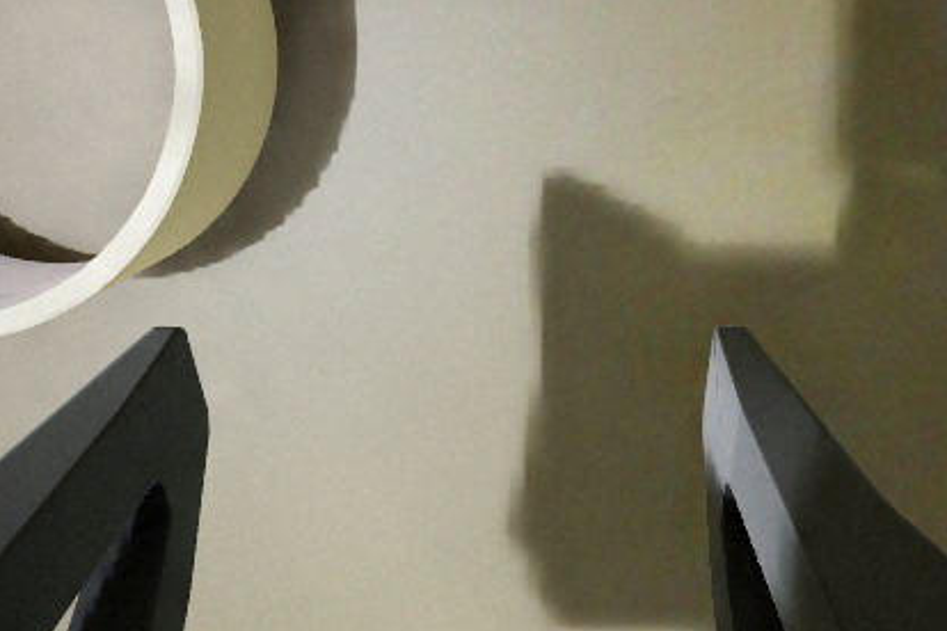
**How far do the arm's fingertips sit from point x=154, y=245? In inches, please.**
3.4 inches

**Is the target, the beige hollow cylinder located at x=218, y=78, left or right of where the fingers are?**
left

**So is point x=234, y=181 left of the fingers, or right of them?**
left

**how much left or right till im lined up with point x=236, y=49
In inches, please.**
left: 1.5 inches

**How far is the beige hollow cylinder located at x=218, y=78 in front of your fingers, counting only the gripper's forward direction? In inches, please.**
2.9 inches

